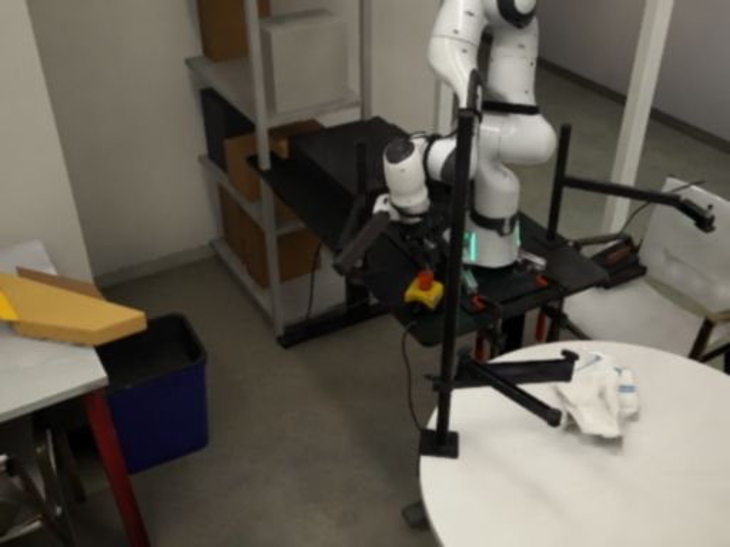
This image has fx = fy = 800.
**Question:** How far from the camera would you say the white towel at (596, 375) is?
**Answer:** 6.1 ft

**Question:** From the camera, how far is the emergency stop box at (422, 298)?
**Answer:** 6.5 ft

**Question:** Out of the black rod stand at (459, 195) and pixel (636, 294), which is closer in?
**Answer:** The black rod stand at (459, 195)

**Question:** Along the viewing direction, how far away is pixel (69, 16)?
**Answer:** 9.3 ft

